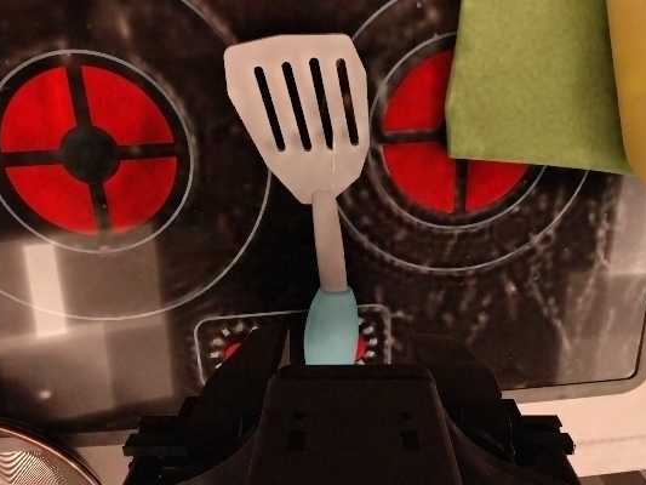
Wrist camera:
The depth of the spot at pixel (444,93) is 15.4 centimeters.
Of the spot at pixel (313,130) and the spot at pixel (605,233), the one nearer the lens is the spot at pixel (313,130).
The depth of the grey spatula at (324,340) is 16.9 centimeters.
